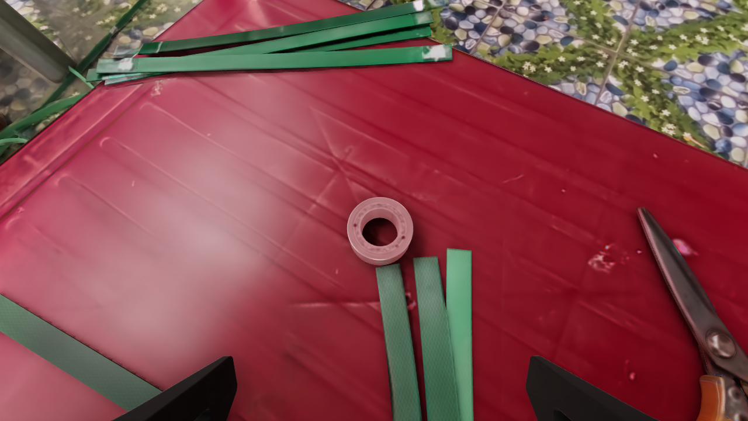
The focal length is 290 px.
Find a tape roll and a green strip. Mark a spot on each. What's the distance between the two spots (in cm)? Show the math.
Tape roll: at (371, 211), depth ≈ 18.4 cm
Green strip: at (172, 64), depth ≈ 24.4 cm
Gap across the image ≈ 21.0 cm
Depth gap = 24.4 − 18.4 = 6.0 cm
Straight-line distance = √(gap across the image² + depth gap²) = √(21.0² + 6.0²) = 21.8 cm
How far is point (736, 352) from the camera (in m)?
0.161
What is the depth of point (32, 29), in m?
0.785
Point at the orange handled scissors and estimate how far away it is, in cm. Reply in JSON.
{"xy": [725, 393], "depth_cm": 15.2}
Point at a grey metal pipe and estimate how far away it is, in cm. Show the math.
Position in the image: (30, 40)
Edges: (15, 59), (39, 31)
Apparent size = √((39 − 15)² + (59 − 31)²) = 37 px
Physical size ≈ 10.1 cm
Distance from the camera = focal length × physical size / apparent size = 290 × 10.1 / 37 = 79.2 cm
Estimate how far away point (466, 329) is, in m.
0.172
